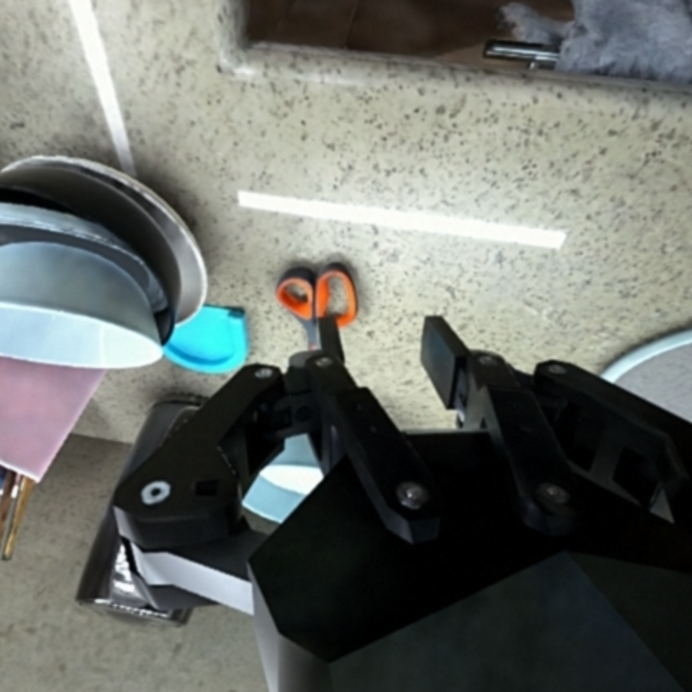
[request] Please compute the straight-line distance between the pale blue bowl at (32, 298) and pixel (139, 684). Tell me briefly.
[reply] Straight line: 53.8 centimeters.
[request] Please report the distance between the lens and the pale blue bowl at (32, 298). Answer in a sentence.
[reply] I'd say 21.0 centimeters.
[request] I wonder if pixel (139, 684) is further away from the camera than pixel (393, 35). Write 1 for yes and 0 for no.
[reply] 1
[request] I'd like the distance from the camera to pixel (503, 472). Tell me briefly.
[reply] Maybe 8.8 centimeters.
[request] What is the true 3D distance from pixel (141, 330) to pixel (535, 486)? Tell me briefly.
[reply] roughly 25.2 centimeters
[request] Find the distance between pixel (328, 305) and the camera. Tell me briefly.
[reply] Estimated at 38.4 centimeters.
